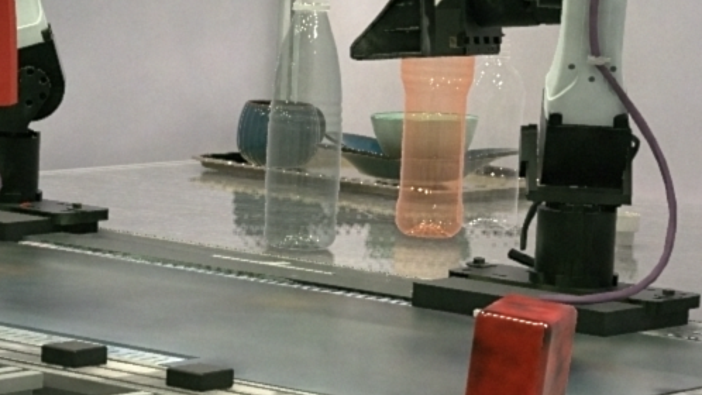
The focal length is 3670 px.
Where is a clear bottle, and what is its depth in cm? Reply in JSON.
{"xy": [292, 226], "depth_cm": 316.1}
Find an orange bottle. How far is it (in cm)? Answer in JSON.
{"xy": [429, 126], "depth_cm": 328.8}
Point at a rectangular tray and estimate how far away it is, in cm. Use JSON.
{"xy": [220, 160], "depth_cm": 374.0}
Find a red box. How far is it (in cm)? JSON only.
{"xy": [522, 357], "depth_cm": 231.1}
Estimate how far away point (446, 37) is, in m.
3.175
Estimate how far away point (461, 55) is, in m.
3.169
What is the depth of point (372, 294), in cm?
291.8
